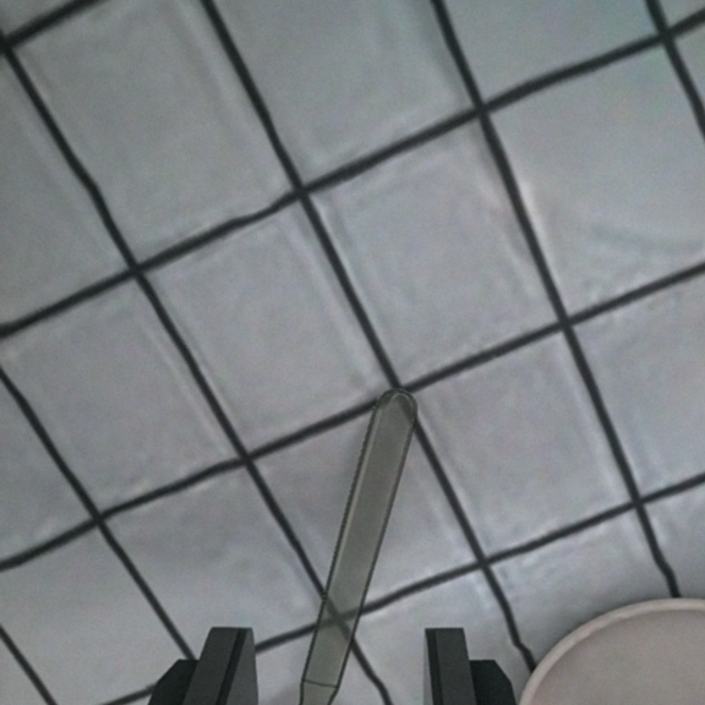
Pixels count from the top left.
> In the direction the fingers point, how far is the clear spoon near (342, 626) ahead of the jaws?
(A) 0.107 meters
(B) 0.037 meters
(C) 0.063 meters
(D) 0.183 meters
(B) 0.037 meters
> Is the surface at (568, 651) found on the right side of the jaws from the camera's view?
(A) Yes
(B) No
(A) Yes
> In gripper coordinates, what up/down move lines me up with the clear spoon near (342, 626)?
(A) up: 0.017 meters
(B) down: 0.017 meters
(B) down: 0.017 meters
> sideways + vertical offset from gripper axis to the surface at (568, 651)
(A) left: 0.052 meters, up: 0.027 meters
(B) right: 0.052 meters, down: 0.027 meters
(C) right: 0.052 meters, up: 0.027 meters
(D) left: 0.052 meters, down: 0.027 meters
(B) right: 0.052 meters, down: 0.027 meters
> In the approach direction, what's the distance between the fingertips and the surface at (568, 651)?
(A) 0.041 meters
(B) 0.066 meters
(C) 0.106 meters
(A) 0.041 meters
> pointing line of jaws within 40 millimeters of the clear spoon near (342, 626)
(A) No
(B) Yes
(B) Yes
